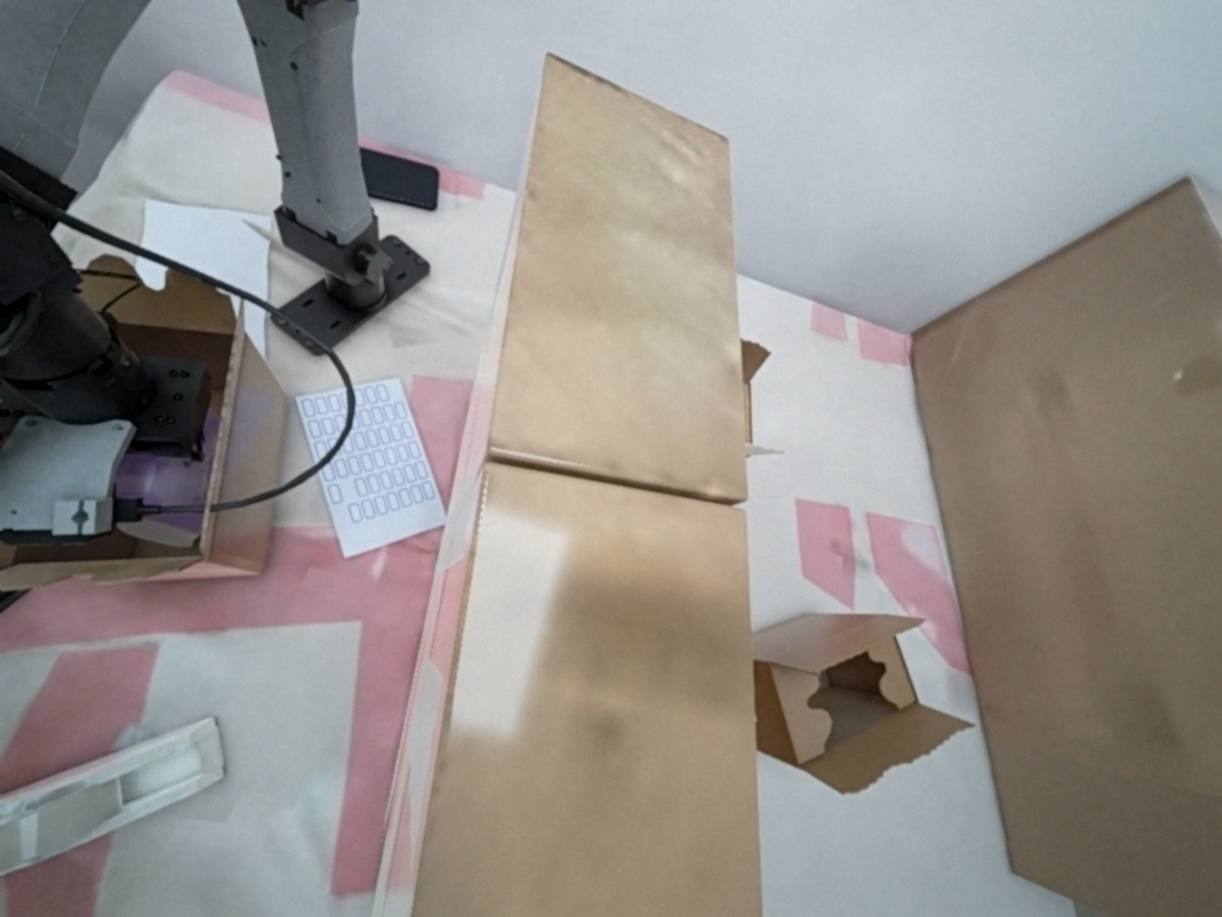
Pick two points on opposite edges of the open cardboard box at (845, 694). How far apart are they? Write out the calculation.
Actual size ≈ 22.6 cm
Edges: (807, 612), (883, 774)
Size in pixels = sqrt((883 - 807)^2 + (774 - 612)^2) = 179 px
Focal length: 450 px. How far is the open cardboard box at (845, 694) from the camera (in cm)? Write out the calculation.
Depth = focal length * actual size / size in pixels = 450 * 22.6 / 179 = 56.8 cm
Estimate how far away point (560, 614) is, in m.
0.147
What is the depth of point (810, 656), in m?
0.485
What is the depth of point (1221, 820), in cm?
52.9
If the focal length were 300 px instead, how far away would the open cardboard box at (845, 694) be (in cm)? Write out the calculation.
Depth = focal length * actual size / size in pixels = 300 * 22.6 / 179 = 37.9 cm
